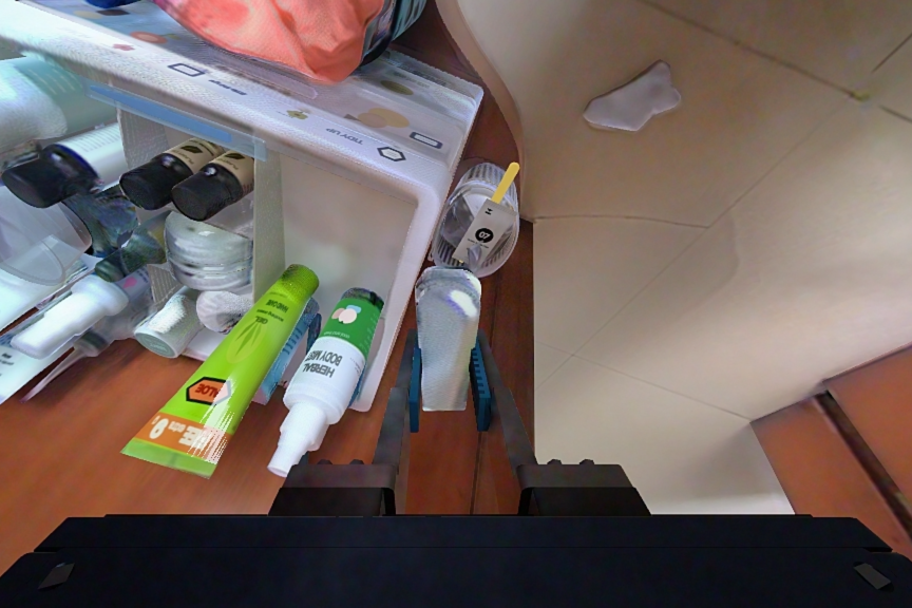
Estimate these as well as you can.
The end-effector-frame vertical offset from the gripper line to the black capped white bottle at (98, 162) comes out to eighty millimetres up.
In this image, the black capped white bottle at (98, 162) sits on the gripper's left.
The fingertips would draw even with the black capped white bottle at (98, 162) after a forward move of sixty-one millimetres.
